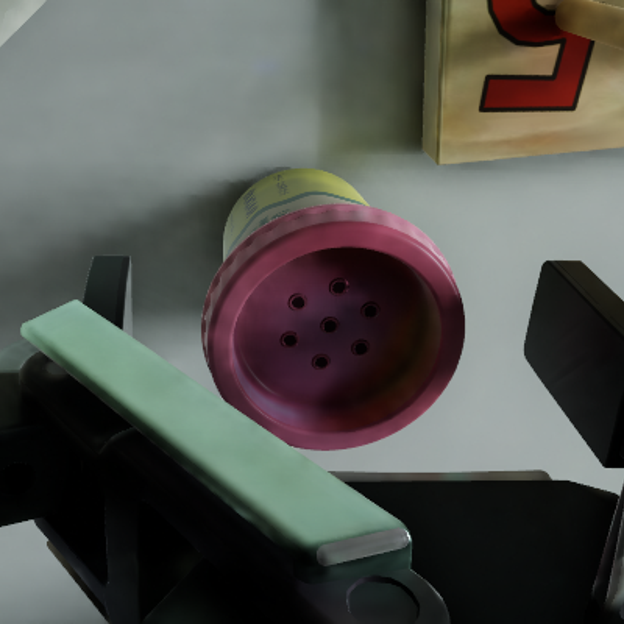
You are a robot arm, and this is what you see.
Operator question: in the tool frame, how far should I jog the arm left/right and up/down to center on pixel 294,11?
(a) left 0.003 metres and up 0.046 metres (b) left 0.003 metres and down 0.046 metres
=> (a) left 0.003 metres and up 0.046 metres
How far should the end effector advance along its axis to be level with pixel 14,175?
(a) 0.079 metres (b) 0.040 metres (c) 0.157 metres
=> (b) 0.040 metres
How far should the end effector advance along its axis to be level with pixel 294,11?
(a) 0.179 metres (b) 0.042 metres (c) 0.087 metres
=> (b) 0.042 metres
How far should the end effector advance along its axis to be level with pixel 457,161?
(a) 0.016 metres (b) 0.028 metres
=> (b) 0.028 metres
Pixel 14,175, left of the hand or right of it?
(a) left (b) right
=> (a) left
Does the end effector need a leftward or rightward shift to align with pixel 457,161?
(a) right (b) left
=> (a) right
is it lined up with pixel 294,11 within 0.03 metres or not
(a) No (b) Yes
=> (a) No
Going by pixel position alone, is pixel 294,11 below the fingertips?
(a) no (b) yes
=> (a) no
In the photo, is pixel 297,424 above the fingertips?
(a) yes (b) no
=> (b) no
